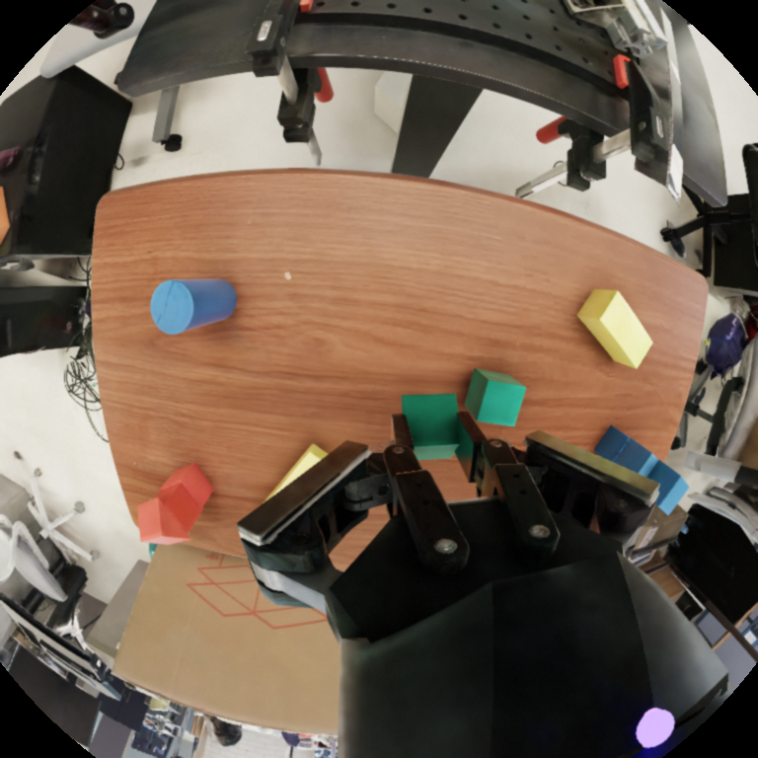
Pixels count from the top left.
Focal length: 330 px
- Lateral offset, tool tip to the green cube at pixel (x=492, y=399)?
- right by 4.6 centimeters
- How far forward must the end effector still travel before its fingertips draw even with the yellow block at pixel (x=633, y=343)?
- 3.2 centimeters
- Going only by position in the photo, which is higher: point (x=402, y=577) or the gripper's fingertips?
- the gripper's fingertips
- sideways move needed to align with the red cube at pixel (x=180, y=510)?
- left by 17.4 centimeters
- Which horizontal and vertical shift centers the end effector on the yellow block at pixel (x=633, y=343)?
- right by 16.5 centimeters / up by 4.5 centimeters
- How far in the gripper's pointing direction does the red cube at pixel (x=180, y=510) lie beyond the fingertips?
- 0.7 centimeters
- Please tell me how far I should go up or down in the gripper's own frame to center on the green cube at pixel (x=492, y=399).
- up by 0.6 centimeters
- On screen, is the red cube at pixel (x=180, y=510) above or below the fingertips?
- below
